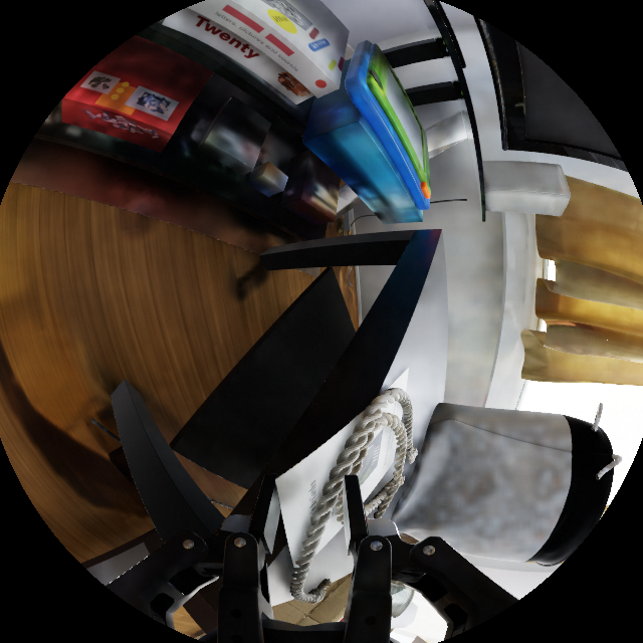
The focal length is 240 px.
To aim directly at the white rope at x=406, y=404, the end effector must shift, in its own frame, down.
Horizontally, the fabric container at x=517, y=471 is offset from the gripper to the right.
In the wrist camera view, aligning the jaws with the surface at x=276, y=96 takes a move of 6.1 centimeters to the left and 38.9 centimeters up.
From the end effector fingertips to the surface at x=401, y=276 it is 25.5 centimeters.
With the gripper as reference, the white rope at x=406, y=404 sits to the right.
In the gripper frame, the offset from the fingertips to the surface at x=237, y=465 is 14.0 centimeters to the left, 19.9 centimeters down and 21.0 centimeters forward.
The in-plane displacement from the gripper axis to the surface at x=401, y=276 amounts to 10.6 centimeters to the right and 11.1 centimeters up.
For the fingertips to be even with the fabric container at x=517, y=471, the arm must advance 13.3 centimeters.
